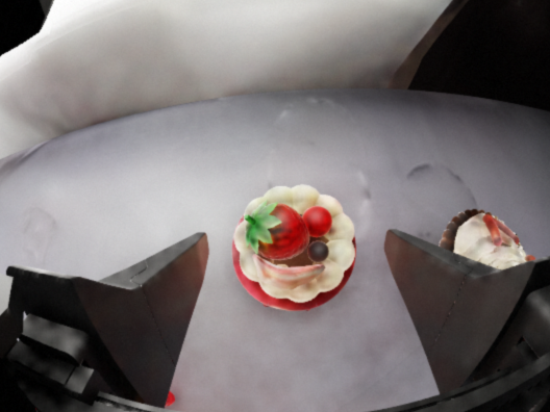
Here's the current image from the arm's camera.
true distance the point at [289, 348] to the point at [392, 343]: 6.5 centimeters
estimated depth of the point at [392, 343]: 13.7 centimeters
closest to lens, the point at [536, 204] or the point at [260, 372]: the point at [260, 372]
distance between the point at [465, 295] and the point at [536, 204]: 23.7 centimeters
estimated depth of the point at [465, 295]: 5.9 centimeters
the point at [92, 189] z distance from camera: 18.3 centimeters
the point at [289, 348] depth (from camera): 14.0 centimeters
